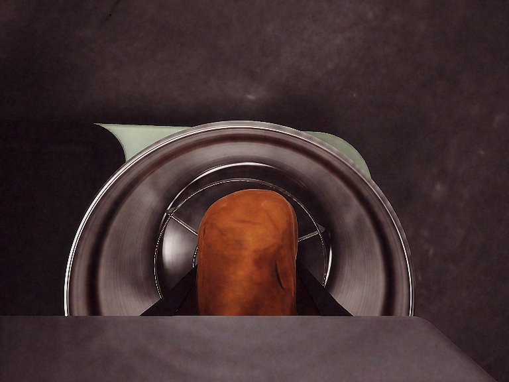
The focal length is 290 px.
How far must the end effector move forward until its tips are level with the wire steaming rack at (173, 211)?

3.5 centimetres

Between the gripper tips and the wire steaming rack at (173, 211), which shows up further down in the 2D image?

the gripper tips

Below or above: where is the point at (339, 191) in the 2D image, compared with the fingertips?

above

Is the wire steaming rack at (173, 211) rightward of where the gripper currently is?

no

